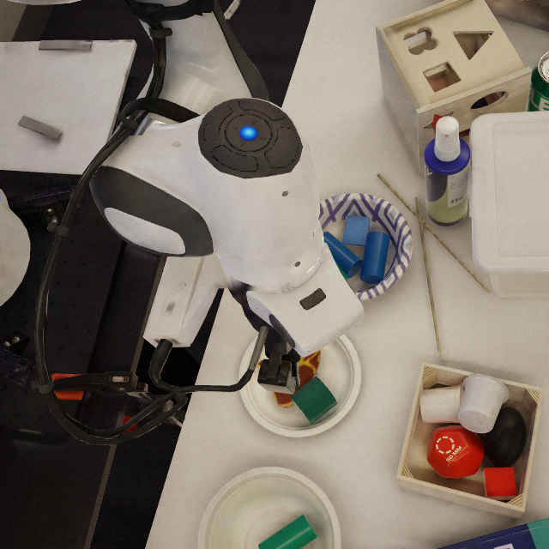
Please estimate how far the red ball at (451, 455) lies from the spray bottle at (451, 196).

about 0.298m

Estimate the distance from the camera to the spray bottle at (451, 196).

about 0.915m

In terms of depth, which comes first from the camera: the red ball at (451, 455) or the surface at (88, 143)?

the red ball at (451, 455)

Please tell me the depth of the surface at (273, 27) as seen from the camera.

about 2.153m

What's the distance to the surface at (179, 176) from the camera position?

about 0.546m

